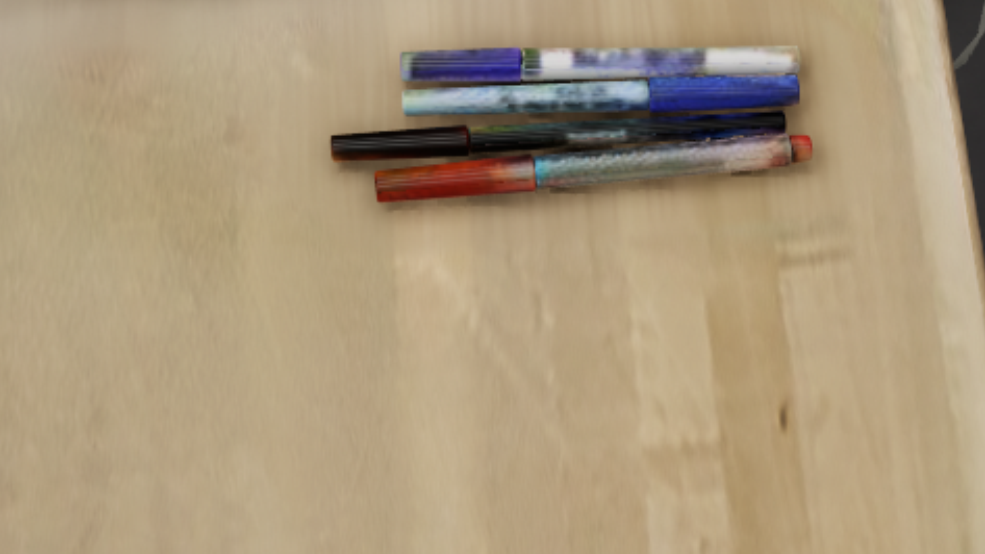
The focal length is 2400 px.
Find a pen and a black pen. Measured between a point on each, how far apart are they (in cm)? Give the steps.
Pen: pixel (756, 61), depth ≈ 85.9 cm
Black pen: pixel (625, 132), depth ≈ 84.5 cm
Difference in the image plane ≈ 5.3 cm
Depth difference = 85.9 - 84.5 = 1.4 cm
Total distance = √(difference in the image plane² + depth difference²) = √(5.3² + 1.4²) = 5.5 cm
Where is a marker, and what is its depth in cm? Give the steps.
Pixel: (611, 167)
Opposite edges: (535, 172), (811, 147)
Span in the image = √((811 - 535)² + (172 - 147)²) = 277 px
True span ≈ 9.8 cm
Distance = focal length × true span / span in the image = 2400 × 9.8 / 277 = 84.9 cm
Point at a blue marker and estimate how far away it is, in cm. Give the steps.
Pixel: (465, 105)
Opposite edges: (402, 105), (649, 94)
Span in the image = √((649 - 402)² + (105 - 94)²) = 247 px
True span ≈ 8.7 cm
Distance = focal length × true span / span in the image = 2400 × 8.7 / 247 = 84.5 cm
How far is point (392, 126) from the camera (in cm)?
85.1
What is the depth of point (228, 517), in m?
0.784
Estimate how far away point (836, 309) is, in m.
0.827
